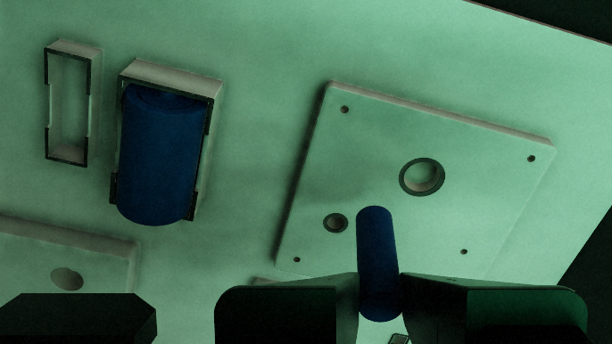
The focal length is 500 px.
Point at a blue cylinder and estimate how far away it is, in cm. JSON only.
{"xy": [372, 247], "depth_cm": 19.2}
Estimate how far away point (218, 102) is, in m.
0.217
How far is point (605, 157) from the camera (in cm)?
24.1
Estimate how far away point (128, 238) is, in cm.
26.5
